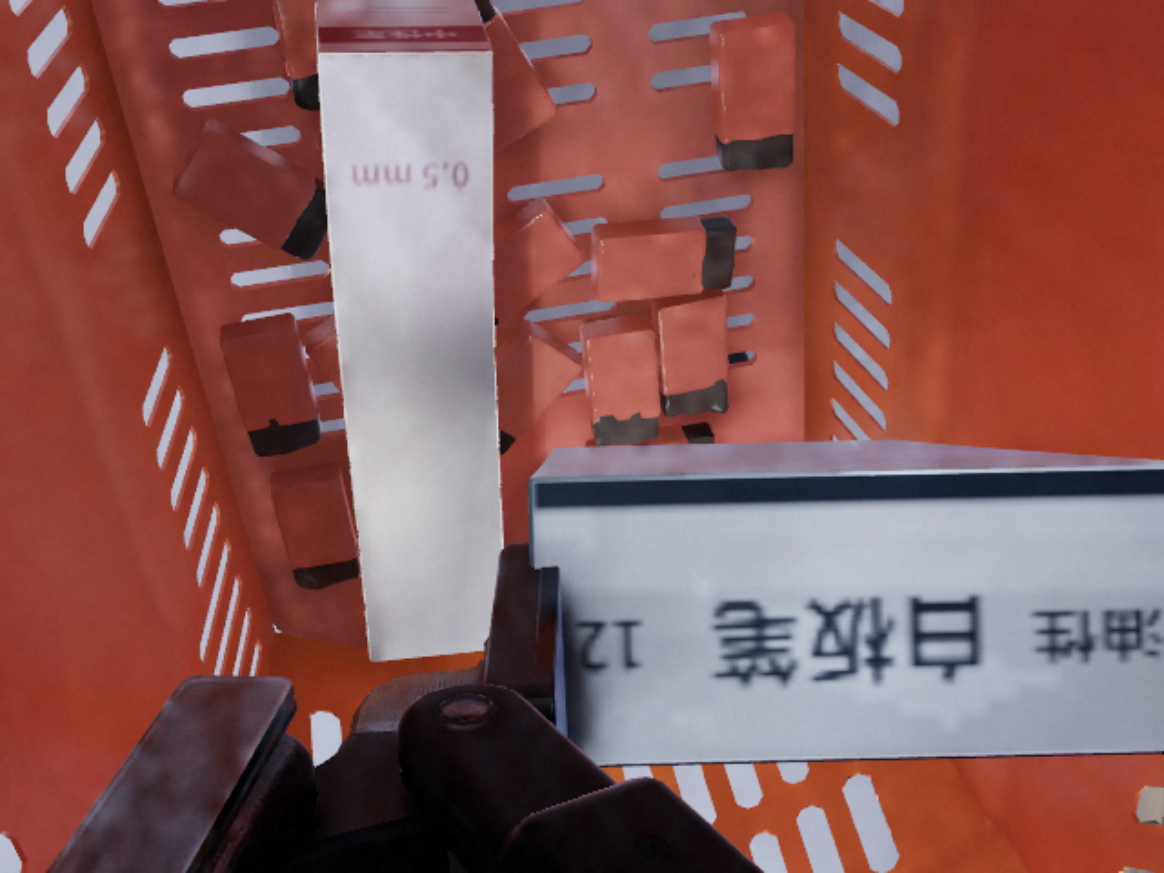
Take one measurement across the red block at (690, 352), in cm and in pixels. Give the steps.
Physical size ≈ 2.3 cm
Opposite edges: (656, 354), (727, 351)
Size in pixels = √((727 - 656)² + (354 - 351)²) = 71 px
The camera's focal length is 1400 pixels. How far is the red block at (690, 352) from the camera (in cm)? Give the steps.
Depth = focal length · physical size / size in pixels = 1400 · 2.3 / 71 = 45.4 cm
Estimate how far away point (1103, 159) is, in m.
0.29
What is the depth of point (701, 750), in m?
0.15
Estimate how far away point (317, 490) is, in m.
0.44
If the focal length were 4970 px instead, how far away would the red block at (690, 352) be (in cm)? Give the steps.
Depth = focal length · physical size / size in pixels = 4970 · 2.3 / 71 = 161.0 cm
